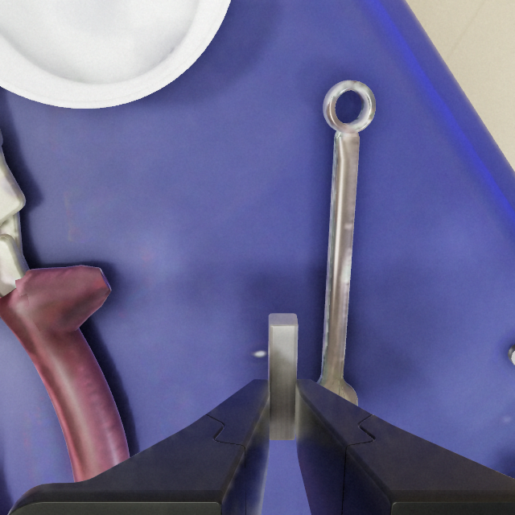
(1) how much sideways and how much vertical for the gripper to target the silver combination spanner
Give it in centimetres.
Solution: right 2.1 / up 2.1
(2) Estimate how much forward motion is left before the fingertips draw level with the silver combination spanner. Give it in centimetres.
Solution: 5.3
